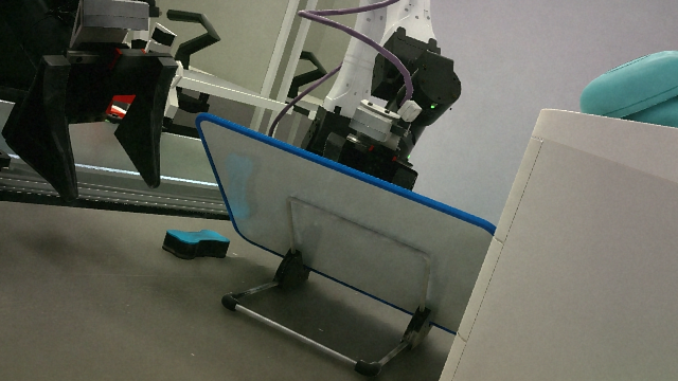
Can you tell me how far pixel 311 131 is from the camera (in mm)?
1151

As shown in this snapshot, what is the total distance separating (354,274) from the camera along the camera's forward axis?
75.2 centimetres

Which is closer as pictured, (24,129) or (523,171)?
(523,171)

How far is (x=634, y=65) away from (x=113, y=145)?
90.9cm

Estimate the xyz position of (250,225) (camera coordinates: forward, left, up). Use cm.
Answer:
(79.1, 9.5, -3.8)

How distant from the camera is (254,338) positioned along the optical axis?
2.016ft

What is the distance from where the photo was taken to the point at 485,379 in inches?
20.42

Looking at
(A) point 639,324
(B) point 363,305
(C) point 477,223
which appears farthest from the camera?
(B) point 363,305

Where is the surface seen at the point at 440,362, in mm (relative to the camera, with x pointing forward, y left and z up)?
(707, -97, -164)

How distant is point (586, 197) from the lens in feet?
1.601

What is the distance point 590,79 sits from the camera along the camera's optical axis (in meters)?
1.241

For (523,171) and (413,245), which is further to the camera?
(413,245)

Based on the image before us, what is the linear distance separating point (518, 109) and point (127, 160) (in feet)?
2.230

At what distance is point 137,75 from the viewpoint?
69.0 centimetres

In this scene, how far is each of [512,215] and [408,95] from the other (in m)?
0.288

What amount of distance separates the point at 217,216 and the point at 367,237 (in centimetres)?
37.6

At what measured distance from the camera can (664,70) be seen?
1.589ft
